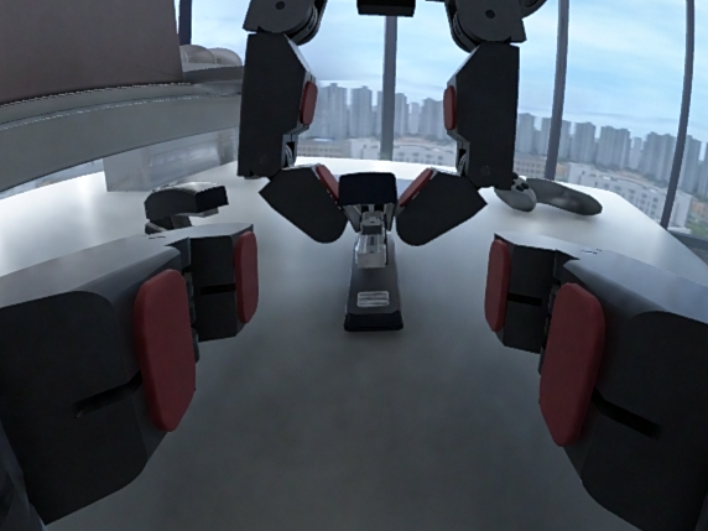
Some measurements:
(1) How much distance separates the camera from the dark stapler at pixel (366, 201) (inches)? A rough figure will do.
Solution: 7in
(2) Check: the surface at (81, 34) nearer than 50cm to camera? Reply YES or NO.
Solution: YES
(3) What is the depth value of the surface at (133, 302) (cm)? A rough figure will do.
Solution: 7cm
